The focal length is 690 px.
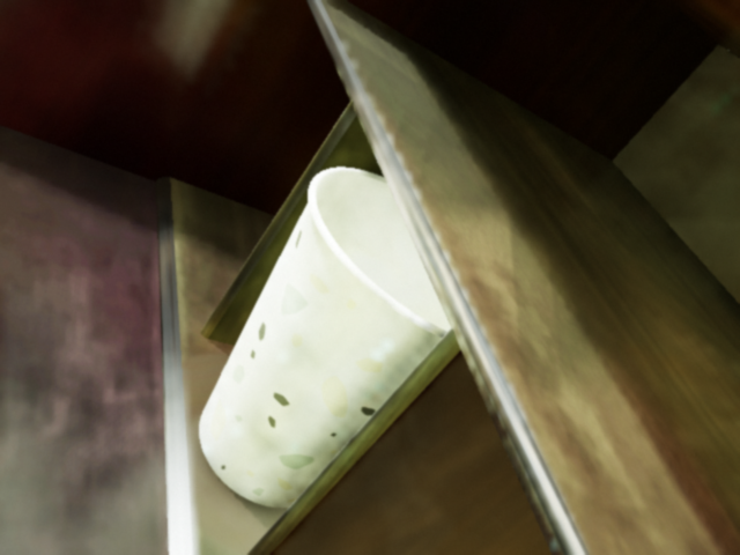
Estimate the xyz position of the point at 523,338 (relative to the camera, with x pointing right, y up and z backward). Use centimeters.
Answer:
(4.0, -1.6, -18.0)

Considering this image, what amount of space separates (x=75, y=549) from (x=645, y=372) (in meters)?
0.19

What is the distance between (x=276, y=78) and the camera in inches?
14.66

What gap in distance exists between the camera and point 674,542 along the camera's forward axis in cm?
14.9

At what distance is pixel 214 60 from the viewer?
1.173 ft

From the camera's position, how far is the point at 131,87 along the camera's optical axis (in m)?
0.36

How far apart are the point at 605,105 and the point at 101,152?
30.6cm

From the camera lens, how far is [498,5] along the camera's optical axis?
37.5 centimetres

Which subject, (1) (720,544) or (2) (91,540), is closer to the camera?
(1) (720,544)

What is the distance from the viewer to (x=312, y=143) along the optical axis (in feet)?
1.33

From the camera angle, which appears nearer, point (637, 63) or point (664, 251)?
point (664, 251)

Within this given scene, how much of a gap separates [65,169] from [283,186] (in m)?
0.12

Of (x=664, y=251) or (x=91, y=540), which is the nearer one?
(x=91, y=540)

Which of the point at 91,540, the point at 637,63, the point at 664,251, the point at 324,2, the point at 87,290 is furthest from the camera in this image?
the point at 637,63

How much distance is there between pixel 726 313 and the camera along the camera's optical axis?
13.24 inches

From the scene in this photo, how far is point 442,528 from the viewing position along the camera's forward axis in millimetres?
236

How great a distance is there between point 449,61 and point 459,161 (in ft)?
0.49

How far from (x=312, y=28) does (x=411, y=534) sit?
0.836ft

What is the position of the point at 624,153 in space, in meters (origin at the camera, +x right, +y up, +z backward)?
(0.172, 0.084, -0.463)

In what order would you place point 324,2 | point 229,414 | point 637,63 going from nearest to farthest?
point 229,414 → point 324,2 → point 637,63

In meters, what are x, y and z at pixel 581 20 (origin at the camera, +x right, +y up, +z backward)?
(0.121, 0.147, -0.393)

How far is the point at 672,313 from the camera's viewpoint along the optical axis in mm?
280

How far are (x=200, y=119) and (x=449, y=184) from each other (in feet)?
0.64
